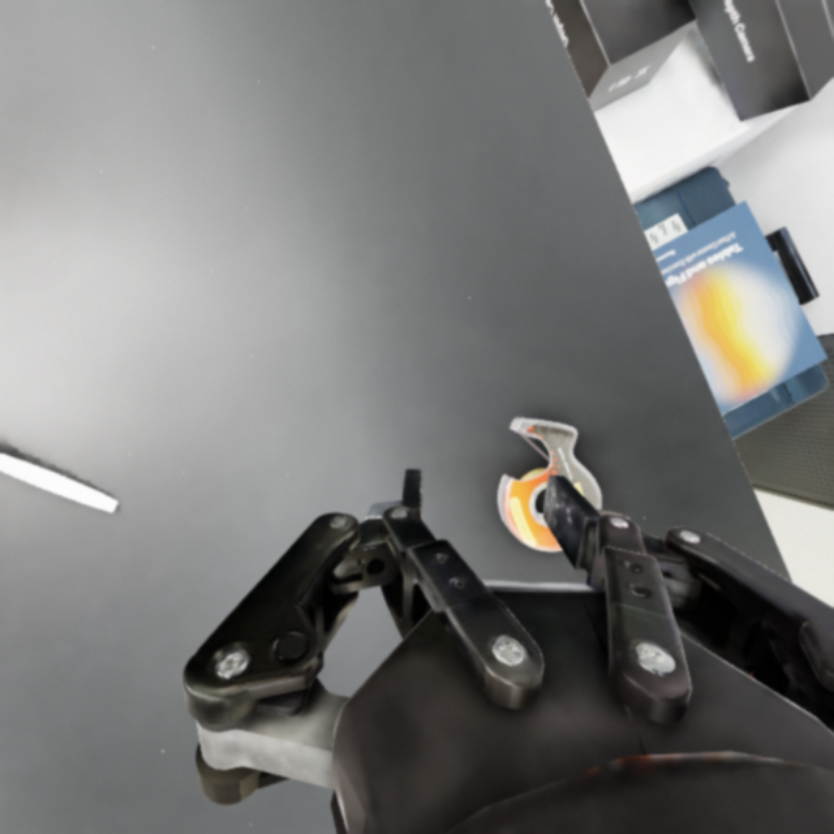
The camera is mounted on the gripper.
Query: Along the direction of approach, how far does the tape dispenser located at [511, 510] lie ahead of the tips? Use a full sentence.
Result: The approach-axis offset between the TCP and the tape dispenser located at [511, 510] is 2.7 inches.
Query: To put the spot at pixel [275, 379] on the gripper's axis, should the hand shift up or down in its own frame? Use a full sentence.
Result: In the gripper's own frame, pointing straight at the spot at pixel [275, 379] requires the gripper to move up.
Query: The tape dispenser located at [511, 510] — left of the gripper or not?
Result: No
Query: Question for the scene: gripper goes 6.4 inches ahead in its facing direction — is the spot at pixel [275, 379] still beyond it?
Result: No
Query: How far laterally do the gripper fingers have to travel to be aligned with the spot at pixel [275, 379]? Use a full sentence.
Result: The lateral offset of the spot at pixel [275, 379] from the gripper fingertips is 5.0 inches to the left.
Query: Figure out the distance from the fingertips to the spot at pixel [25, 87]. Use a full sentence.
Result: The spot at pixel [25, 87] is located 15.1 inches from the end effector's fingertips.
